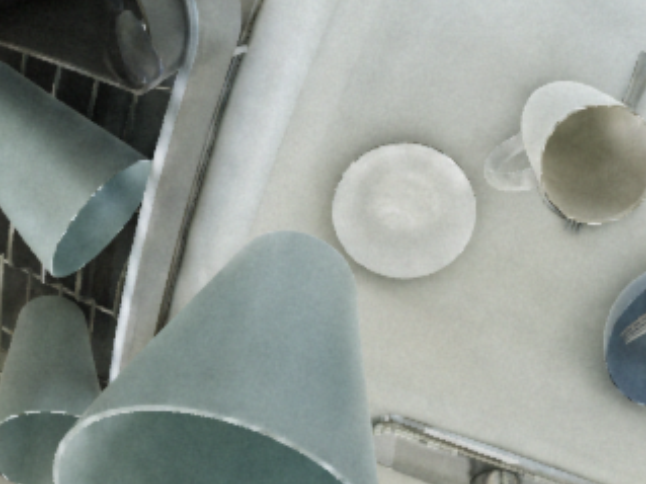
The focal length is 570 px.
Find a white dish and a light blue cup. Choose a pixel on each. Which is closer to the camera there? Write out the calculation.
White dish: at (401, 199), depth ≈ 56.5 cm
Light blue cup: at (21, 156), depth ≈ 26.2 cm
Compare the depths: 26.2 < 56.5
Closer: light blue cup
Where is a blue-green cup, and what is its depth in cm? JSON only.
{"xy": [189, 426], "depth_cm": 19.7}
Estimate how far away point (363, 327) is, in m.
0.515
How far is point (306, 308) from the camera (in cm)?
17.0
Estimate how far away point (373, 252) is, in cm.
57.5
